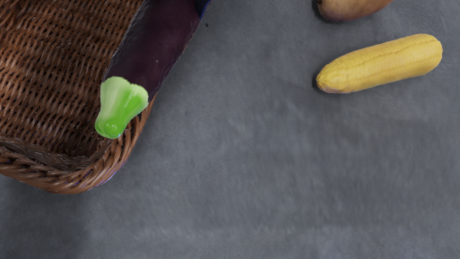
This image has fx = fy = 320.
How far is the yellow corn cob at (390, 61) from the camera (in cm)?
30.3
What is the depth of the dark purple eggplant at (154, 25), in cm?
17.8
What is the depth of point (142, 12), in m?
0.174
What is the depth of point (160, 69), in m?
0.166
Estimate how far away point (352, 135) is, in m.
0.301
